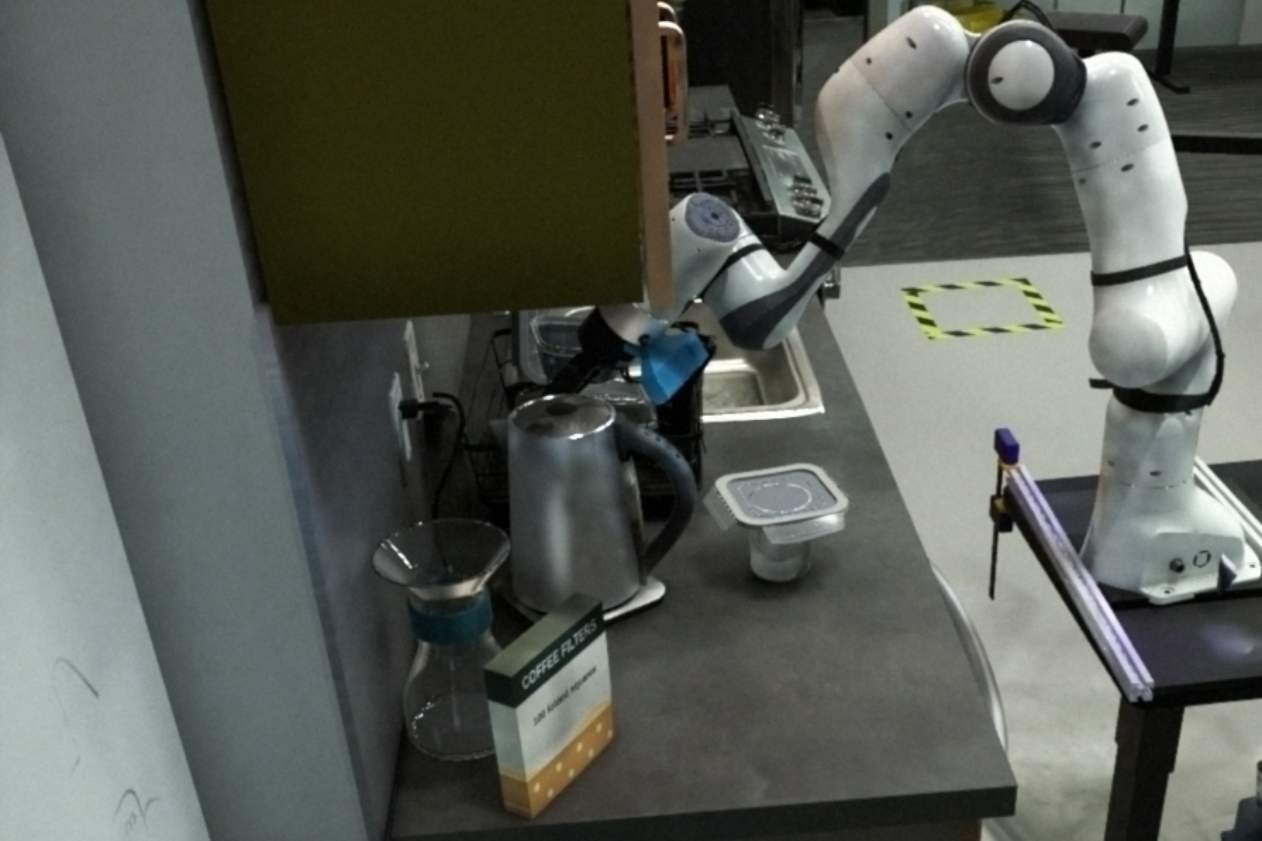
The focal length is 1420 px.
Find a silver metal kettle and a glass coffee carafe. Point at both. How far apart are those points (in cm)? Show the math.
Silver metal kettle: pixel (595, 512), depth ~ 157.1 cm
Glass coffee carafe: pixel (424, 561), depth ~ 141.6 cm
Difference across the image ~ 16.7 cm
Depth difference = 157.1 - 141.6 = 15.5 cm
Straight-line distance = sqrt(difference across the image**2 + depth difference**2) = sqrt(16.7**2 + 15.5**2) = 22.8 cm
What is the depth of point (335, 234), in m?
1.034
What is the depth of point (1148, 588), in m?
1.763
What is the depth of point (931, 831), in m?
1.417
